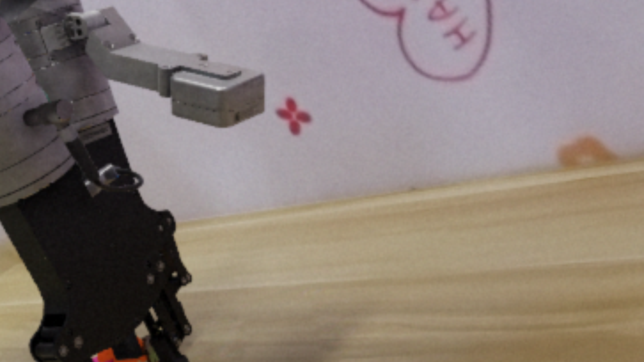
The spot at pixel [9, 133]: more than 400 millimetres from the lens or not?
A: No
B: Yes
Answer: B
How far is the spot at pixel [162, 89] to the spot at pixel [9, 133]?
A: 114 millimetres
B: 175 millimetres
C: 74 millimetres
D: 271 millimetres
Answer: A
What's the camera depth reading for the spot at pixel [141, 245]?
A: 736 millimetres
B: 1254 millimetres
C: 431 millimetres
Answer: A
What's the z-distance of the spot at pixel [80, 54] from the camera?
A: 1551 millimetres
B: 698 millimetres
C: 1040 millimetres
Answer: B
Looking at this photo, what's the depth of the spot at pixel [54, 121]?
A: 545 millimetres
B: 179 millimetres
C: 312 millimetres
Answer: A
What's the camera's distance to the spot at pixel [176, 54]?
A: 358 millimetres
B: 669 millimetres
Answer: B
